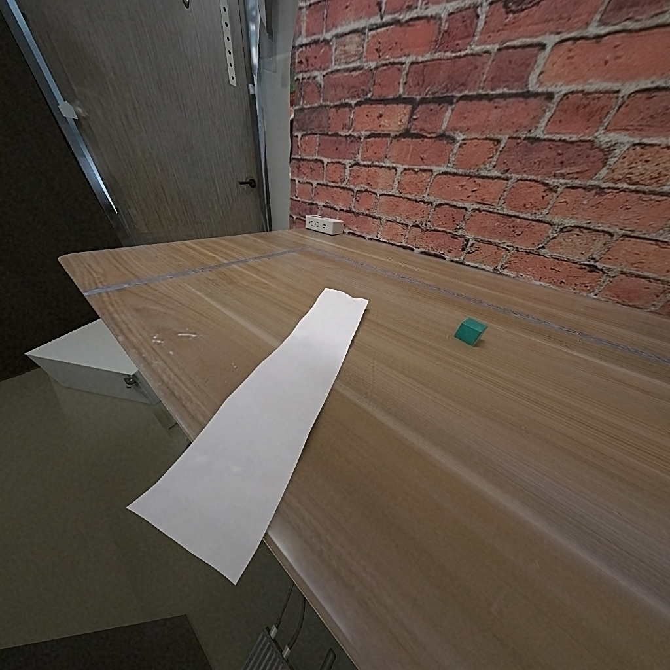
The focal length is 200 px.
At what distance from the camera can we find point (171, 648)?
44.3 cm

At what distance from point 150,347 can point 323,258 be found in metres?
0.42

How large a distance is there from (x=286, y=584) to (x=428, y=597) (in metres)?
0.88

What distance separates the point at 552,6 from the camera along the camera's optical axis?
1.216ft

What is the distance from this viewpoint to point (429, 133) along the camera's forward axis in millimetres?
538

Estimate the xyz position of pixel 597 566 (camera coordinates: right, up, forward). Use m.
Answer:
(0.155, -0.137, 0.117)

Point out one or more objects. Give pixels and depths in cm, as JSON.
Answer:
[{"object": "white paper strip", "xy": [207, 496], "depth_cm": 12.4}, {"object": "white power outlet box", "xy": [318, 222], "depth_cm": 75.9}]

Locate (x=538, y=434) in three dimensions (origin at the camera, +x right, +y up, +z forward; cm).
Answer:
(18.5, -9.1, 18.1)

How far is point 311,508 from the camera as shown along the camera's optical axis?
12.5cm

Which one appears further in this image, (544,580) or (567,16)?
(567,16)

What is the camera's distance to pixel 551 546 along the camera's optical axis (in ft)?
0.40

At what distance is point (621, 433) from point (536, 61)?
0.70m

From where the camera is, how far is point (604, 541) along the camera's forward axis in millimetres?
127

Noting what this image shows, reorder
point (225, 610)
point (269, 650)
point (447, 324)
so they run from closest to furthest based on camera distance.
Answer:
point (447, 324), point (269, 650), point (225, 610)

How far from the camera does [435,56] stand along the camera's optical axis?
472 millimetres

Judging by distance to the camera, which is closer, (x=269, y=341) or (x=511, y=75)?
(x=269, y=341)

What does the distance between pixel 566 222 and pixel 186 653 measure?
1.35m

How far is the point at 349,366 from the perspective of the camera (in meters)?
0.23
